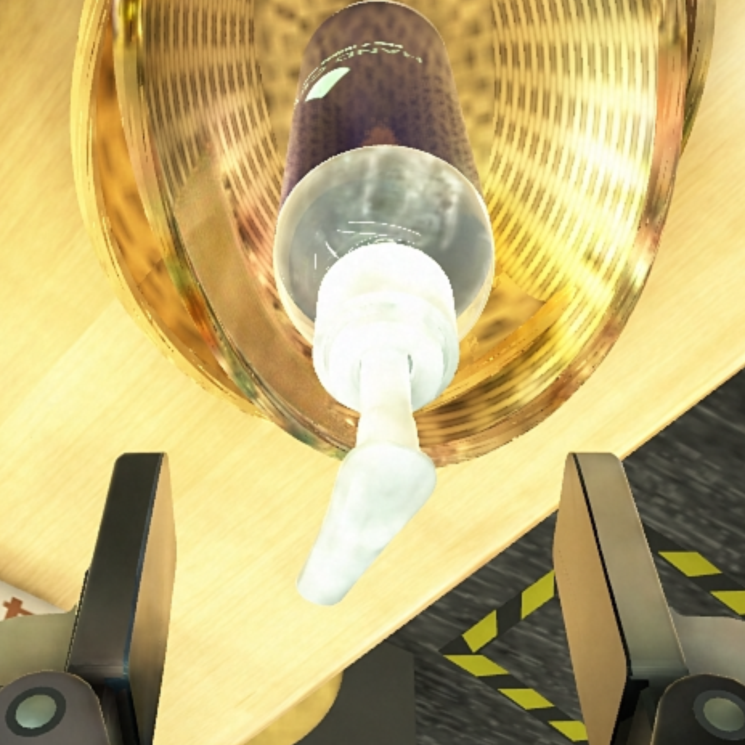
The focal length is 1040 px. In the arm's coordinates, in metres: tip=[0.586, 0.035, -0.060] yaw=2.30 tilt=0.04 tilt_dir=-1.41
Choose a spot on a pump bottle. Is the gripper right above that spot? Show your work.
Pump bottle: pixel (370, 276)
Where the gripper would land: (366, 454)
Error right in the picture: about 0.000 m
Error up in the picture: about 0.006 m
Picture right, in the arm's axes = (cos(yaw), sin(yaw)) = (cos(2.30), sin(2.30)) = (-0.666, 0.746)
Picture up, in the arm's axes = (-sin(yaw), cos(yaw)) = (-0.746, -0.666)
Move = error right * picture right + error up * picture up = 0.000 * (-0.666, 0.746) + 0.006 * (-0.746, -0.666) = (-0.004, -0.004) m
Target = tip + move = (0.586, 0.035) + (-0.004, -0.004) = (0.582, 0.031) m
Distance to move = sqrt((-0.004)^2 + (-0.004)^2) = 0.006 m
Lined up (within 0.02 m)? 0.006 < 0.02, so yes
